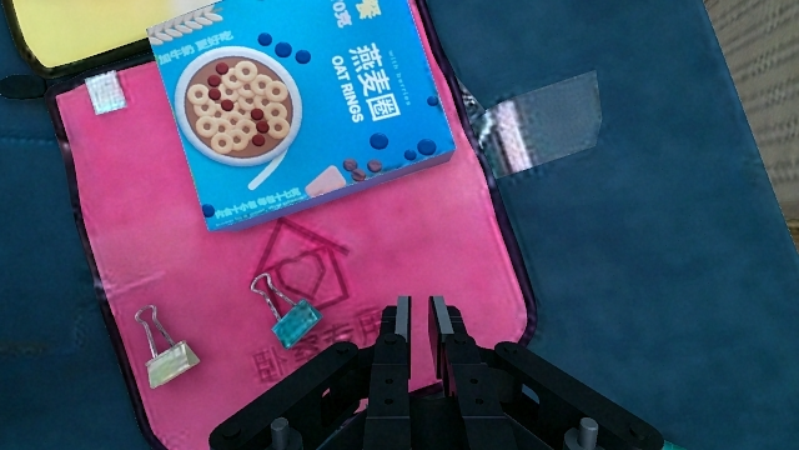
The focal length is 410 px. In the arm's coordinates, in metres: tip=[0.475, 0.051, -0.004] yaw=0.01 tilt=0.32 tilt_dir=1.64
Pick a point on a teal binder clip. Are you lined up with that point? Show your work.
Teal binder clip: at (301, 321)
Spot straight below the gripper: (416, 291)
Offset right in the image ~ -0.079 m
Offset up in the image ~ -0.019 m
Image right, in the arm's axes = (cos(yaw), sin(yaw)) = (cos(0.01), sin(0.01)) = (1.000, 0.010)
Image up, in the arm's axes = (-sin(yaw), cos(yaw)) = (-0.010, 1.000)
Move = offset right * image right + offset up * image up = -0.079 * (1.000, 0.010) + (-0.019) * (-0.010, 1.000) = (-0.079, -0.020) m
Target = tip + move = (0.475, 0.051) + (-0.079, -0.020) = (0.396, 0.031) m
Length of the move = sqrt((-0.079)**2 + (-0.020)**2) = 0.081 m
Lined up (within 0.02 m)? 0.081 >= 0.02, so no
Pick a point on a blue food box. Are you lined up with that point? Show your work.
Blue food box: at (280, 129)
Spot straight below the gripper: (416, 291)
Offset right in the image ~ -0.086 m
Offset up in the image ~ 0.107 m
Image right, in the arm's axes = (cos(yaw), sin(yaw)) = (cos(0.01), sin(0.01)) = (1.000, 0.010)
Image up, in the arm's axes = (-sin(yaw), cos(yaw)) = (-0.010, 1.000)
Move = offset right * image right + offset up * image up = -0.086 * (1.000, 0.010) + 0.107 * (-0.010, 1.000) = (-0.087, 0.106) m
Target = tip + move = (0.475, 0.051) + (-0.087, 0.106) = (0.388, 0.157) m
Length of the move = sqrt((-0.087)**2 + 0.106**2) = 0.137 m
Lined up (within 0.02 m)? 0.137 >= 0.02, so no
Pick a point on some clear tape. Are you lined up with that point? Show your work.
Clear tape: at (511, 145)
Spot straight below the gripper: (416, 291)
Offset right in the image ~ 0.070 m
Offset up in the image ~ 0.107 m
Image right, in the arm's axes = (cos(yaw), sin(yaw)) = (cos(0.01), sin(0.01)) = (1.000, 0.010)
Image up, in the arm's axes = (-sin(yaw), cos(yaw)) = (-0.010, 1.000)
Move = offset right * image right + offset up * image up = 0.070 * (1.000, 0.010) + 0.107 * (-0.010, 1.000) = (0.069, 0.108) m
Target = tip + move = (0.475, 0.051) + (0.069, 0.108) = (0.544, 0.159) m
Length of the move = sqrt(0.069**2 + 0.108**2) = 0.128 m
Lined up (within 0.02 m)? 0.128 >= 0.02, so no
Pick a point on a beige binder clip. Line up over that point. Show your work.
Beige binder clip: at (180, 353)
Spot straight below the gripper: (416, 291)
Offset right in the image ~ -0.165 m
Offset up in the image ~ -0.042 m
Image right, in the arm's axes = (cos(yaw), sin(yaw)) = (cos(0.01), sin(0.01)) = (1.000, 0.010)
Image up, in the arm's axes = (-sin(yaw), cos(yaw)) = (-0.010, 1.000)
Move = offset right * image right + offset up * image up = -0.165 * (1.000, 0.010) + (-0.042) * (-0.010, 1.000) = (-0.165, -0.044) m
Target = tip + move = (0.475, 0.051) + (-0.165, -0.044) = (0.310, 0.007) m
Length of the move = sqrt((-0.165)**2 + (-0.044)**2) = 0.171 m
Lined up before moving (within 0.02 m)? 0.171 >= 0.02, so no
